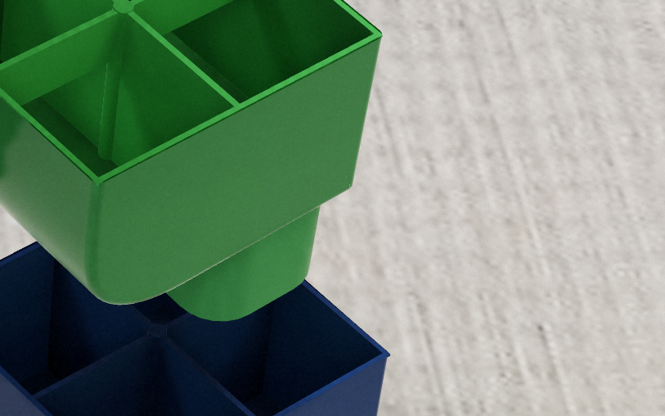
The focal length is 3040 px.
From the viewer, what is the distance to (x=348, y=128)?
528 millimetres

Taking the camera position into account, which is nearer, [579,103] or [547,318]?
[547,318]

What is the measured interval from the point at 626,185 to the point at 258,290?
0.182 metres

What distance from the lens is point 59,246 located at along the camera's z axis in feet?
1.645

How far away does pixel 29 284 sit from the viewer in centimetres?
59.1

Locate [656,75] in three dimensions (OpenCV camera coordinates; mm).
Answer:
(78, -32, 737)

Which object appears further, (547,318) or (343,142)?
(547,318)

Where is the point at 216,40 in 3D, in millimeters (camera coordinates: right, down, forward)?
(-21, -30, 554)

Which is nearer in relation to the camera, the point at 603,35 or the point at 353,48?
the point at 353,48

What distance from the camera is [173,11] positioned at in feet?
1.724

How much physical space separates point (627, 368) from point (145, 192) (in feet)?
0.641

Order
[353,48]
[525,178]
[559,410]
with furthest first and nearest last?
[525,178], [559,410], [353,48]

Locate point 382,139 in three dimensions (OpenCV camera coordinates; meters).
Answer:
(0.012, -0.016, 0.708)

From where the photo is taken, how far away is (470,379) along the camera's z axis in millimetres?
653

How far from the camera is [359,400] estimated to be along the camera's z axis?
577mm

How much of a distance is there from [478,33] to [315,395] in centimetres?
19.6

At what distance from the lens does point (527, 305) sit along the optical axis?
0.672m

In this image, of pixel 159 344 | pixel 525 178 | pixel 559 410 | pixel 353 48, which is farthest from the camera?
pixel 525 178

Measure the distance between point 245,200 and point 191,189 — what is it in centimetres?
1.7

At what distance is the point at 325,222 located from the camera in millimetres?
685

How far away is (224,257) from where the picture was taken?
1.721ft

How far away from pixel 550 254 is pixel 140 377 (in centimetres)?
13.9

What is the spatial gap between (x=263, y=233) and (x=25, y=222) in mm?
45
